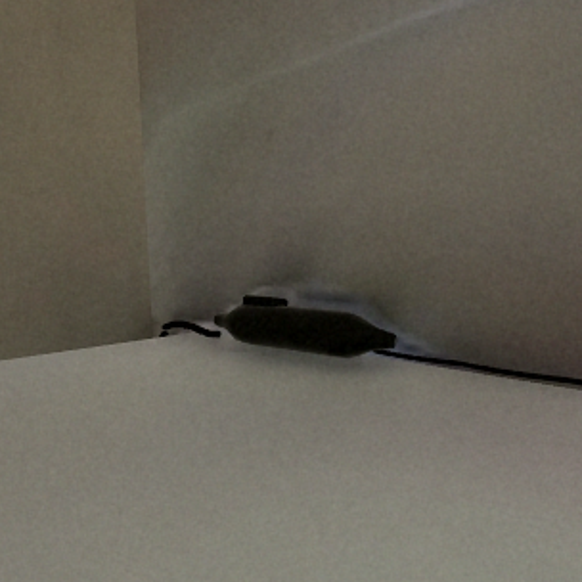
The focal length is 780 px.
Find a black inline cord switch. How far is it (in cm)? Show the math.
Pixel: (339, 341)
Endpoints: (302, 352), (309, 308)
Size in the image = √((309 − 302)² + (352 − 308)²) = 45 px
Physical size ≈ 1.6 cm
Depth = focal length × physical size / size in the image = 780 × 1.6 / 45 = 27.7 cm
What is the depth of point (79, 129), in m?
0.351
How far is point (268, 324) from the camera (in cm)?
29.1
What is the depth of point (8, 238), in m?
0.334
